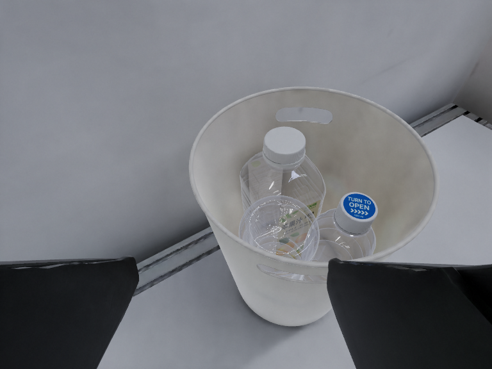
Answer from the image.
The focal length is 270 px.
the spot at pixel (405, 201) z distance from camera = 23.4 centimeters.
the spot at pixel (114, 339) z distance from camera = 36.0 centimeters.
the spot at pixel (200, 321) z distance from camera = 36.9 centimeters.
the spot at pixel (114, 339) vertical misalignment, end effector frame = 28.1 centimeters down.
wrist cam up-down from the tool axis to the spot at pixel (200, 321) = 26.7 centimeters down.
TCP lateral offset to the spot at pixel (405, 201) = 14.5 centimeters to the right.
the spot at pixel (200, 321) left/right from fingers = 5.7 centimeters to the left.
sideways alignment to the spot at pixel (114, 339) = 17.0 centimeters to the left.
